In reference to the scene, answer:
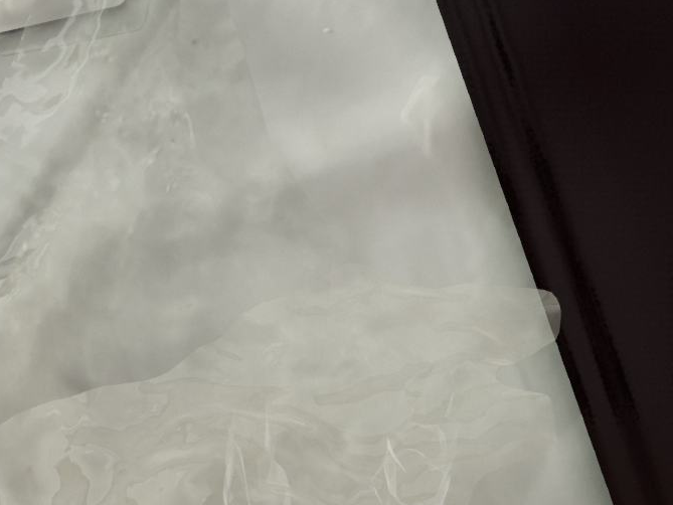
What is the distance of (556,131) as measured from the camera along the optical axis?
0.199 m

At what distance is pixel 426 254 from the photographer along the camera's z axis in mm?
235

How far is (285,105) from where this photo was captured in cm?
25.8

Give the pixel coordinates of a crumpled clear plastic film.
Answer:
[381,415]

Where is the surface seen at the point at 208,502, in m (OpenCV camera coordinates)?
(-0.056, 0.108, 0.221)

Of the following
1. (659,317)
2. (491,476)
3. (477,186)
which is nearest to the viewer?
(659,317)

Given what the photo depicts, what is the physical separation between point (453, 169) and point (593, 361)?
3.69 inches

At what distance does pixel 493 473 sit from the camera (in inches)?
8.42

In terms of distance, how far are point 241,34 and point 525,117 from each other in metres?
0.152

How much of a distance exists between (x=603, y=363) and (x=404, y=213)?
3.72 inches

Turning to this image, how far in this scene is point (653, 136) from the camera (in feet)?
0.633

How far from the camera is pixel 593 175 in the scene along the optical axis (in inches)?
7.72

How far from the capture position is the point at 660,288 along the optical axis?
190 mm

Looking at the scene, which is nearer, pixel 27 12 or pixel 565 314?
pixel 565 314

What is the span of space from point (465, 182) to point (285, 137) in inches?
3.39

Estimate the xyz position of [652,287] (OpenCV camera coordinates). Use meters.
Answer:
(0.105, 0.012, 0.191)

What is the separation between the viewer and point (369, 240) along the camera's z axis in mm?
238

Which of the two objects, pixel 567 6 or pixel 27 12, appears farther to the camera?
pixel 27 12
